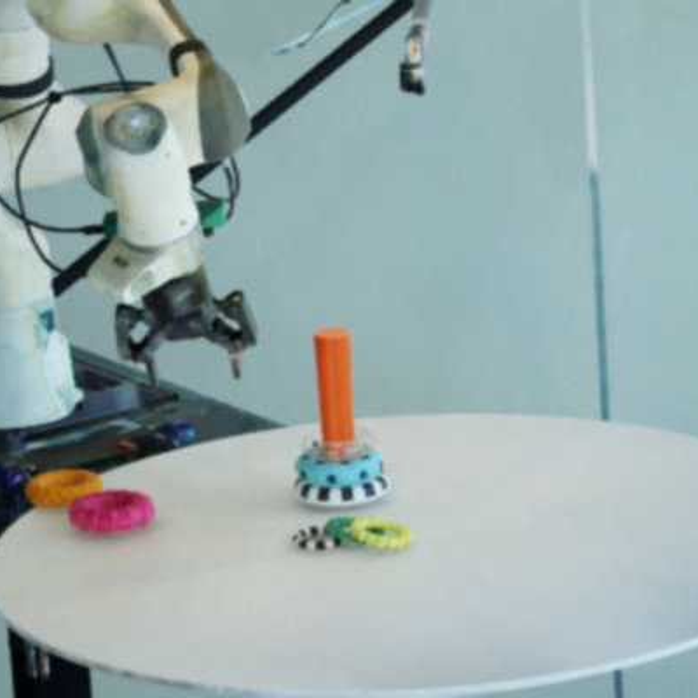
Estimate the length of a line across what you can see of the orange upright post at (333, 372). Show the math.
True size ≈ 12.7 cm
Edge pixels: (331, 328), (337, 441)
Size in pixels = sqrt((337 - 331)^2 + (441 - 328)^2) = 113 px
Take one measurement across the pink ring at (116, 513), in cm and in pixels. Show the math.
True size ≈ 9.6 cm
Edge pixels: (68, 511), (154, 511)
Size in pixels = 154 - 68 = 86 px
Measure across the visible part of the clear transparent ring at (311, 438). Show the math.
True size ≈ 8.1 cm
Edge pixels: (302, 446), (374, 442)
Size in pixels = sqrt((374 - 302)^2 + (446 - 442)^2) = 72 px
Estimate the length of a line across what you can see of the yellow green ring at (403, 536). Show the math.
True size ≈ 6.7 cm
Edge pixels: (351, 528), (412, 537)
Size in pixels = sqrt((412 - 351)^2 + (537 - 528)^2) = 62 px
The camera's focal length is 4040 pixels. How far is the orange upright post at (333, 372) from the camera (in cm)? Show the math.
Depth = focal length * true size / size in pixels = 4040 * 12.7 / 113 = 454.1 cm
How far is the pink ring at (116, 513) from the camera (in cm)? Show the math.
Depth = focal length * true size / size in pixels = 4040 * 9.6 / 86 = 451.0 cm
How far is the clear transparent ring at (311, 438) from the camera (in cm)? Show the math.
Depth = focal length * true size / size in pixels = 4040 * 8.1 / 72 = 454.5 cm
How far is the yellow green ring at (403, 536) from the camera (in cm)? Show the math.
Depth = focal length * true size / size in pixels = 4040 * 6.7 / 62 = 436.6 cm
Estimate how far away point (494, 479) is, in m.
4.559
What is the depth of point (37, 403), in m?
4.889
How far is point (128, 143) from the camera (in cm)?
419.6
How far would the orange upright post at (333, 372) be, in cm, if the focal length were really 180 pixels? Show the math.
Depth = focal length * true size / size in pixels = 180 * 12.7 / 113 = 20.2 cm
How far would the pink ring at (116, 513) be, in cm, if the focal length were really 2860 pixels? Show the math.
Depth = focal length * true size / size in pixels = 2860 * 9.6 / 86 = 319.3 cm
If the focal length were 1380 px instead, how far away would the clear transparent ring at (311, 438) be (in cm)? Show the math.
Depth = focal length * true size / size in pixels = 1380 * 8.1 / 72 = 155.2 cm
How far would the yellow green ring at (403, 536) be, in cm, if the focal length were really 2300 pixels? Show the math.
Depth = focal length * true size / size in pixels = 2300 * 6.7 / 62 = 248.5 cm
